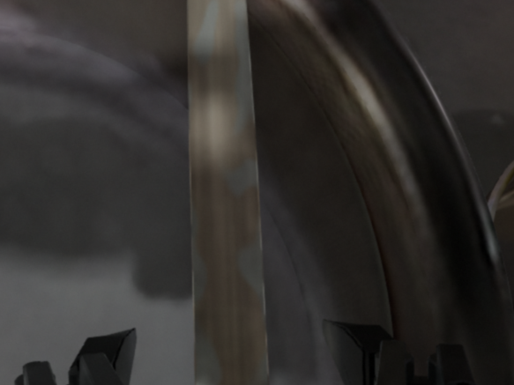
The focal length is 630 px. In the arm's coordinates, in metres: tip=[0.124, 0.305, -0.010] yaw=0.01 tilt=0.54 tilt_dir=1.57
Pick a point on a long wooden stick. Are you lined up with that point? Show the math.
Long wooden stick: at (227, 60)
Where the gripper would land: (223, 373)
Offset right in the picture ~ 0.004 m
Offset up in the picture ~ 0.099 m
Picture right, in the arm's axes = (cos(yaw), sin(yaw)) = (cos(0.01), sin(0.01)) = (1.000, 0.010)
Picture up, in the arm's axes = (-sin(yaw), cos(yaw)) = (-0.010, 1.000)
Move = offset right * picture right + offset up * picture up = 0.004 * (1.000, 0.010) + 0.099 * (-0.010, 1.000) = (0.003, 0.099) m
Goal = tip + move = (0.124, 0.305) + (0.003, 0.099) = (0.127, 0.404) m
Length of the move = sqrt(0.003**2 + 0.099**2) = 0.099 m
Lined up (within 0.02 m)? 0.099 >= 0.02, so no
